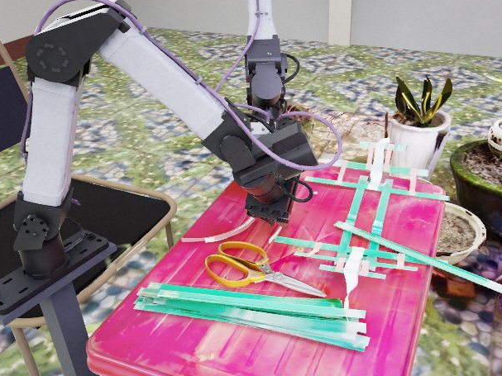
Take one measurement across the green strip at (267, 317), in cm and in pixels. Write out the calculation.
Physical size ≈ 30.7 cm
Endpoints: (153, 301), (357, 330)
Size in the image = √((357 - 153)² + (330 - 301)²) = 206 px
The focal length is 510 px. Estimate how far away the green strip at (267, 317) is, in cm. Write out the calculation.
Distance from the camera = focal length × physical size / size in the image = 510 × 30.7 / 206 = 76.0 cm
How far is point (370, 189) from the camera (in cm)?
108.6
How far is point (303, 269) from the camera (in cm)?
86.9
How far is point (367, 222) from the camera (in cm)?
98.9
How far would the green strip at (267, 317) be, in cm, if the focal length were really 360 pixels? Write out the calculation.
Distance from the camera = focal length × physical size / size in the image = 360 × 30.7 / 206 = 53.7 cm
